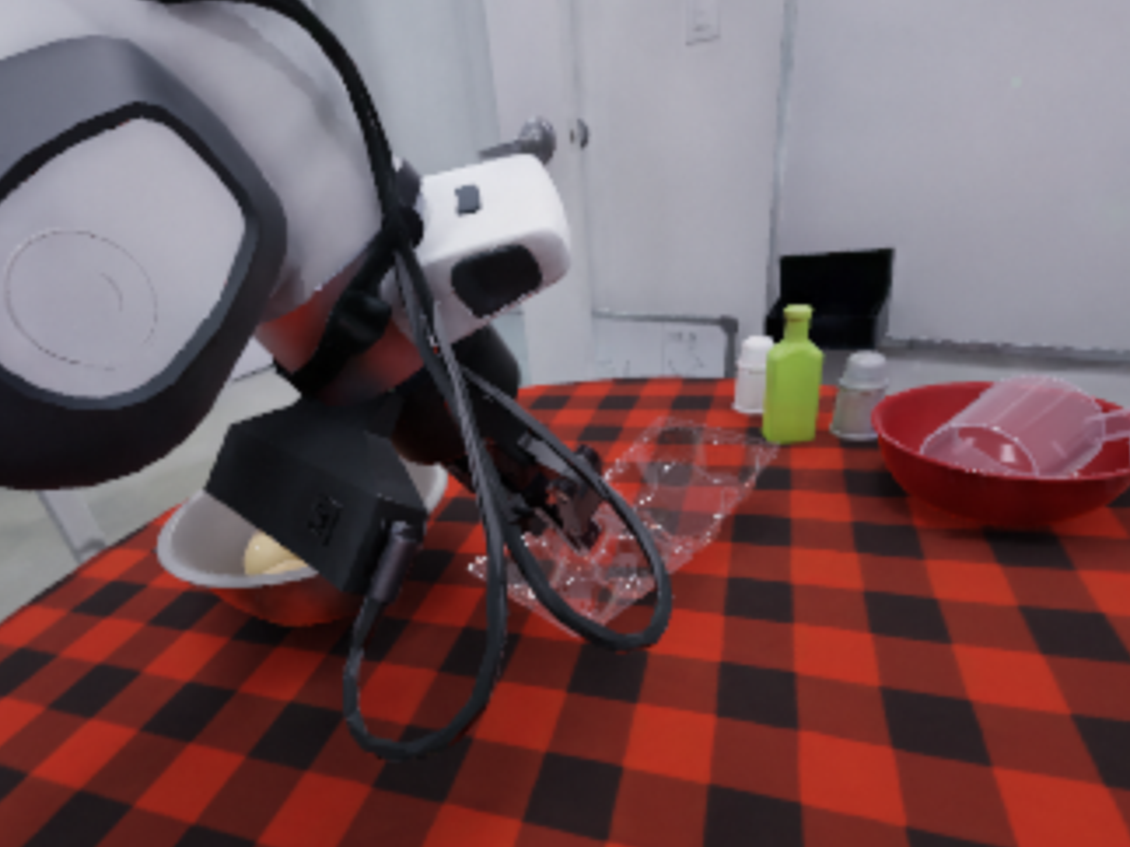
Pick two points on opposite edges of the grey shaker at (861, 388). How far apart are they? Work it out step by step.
Real span ≈ 7.6 cm
Opposite edges: (851, 440), (869, 354)
Apparent span = √((869 − 851)² + (440 − 354)²) = 88 px
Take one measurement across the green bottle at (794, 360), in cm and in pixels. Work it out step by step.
Real span ≈ 12.2 cm
Opposite edges: (787, 444), (799, 304)
Apparent span = √((799 − 787)² + (444 − 304)²) = 141 px
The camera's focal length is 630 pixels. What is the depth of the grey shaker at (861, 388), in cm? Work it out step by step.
Distance from the camera = focal length × real span ÷ apparent span = 630 × 7.6 ÷ 88 = 54.4 cm
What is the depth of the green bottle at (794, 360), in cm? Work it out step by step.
Distance from the camera = focal length × real span ÷ apparent span = 630 × 12.2 ÷ 141 = 54.5 cm
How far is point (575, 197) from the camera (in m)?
1.342
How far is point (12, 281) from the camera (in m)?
0.133
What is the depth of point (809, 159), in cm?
118.8
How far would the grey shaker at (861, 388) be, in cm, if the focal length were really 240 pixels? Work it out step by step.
Distance from the camera = focal length × real span ÷ apparent span = 240 × 7.6 ÷ 88 = 20.7 cm
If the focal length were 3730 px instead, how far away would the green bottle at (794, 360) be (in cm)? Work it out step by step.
Distance from the camera = focal length × real span ÷ apparent span = 3730 × 12.2 ÷ 141 = 322.7 cm
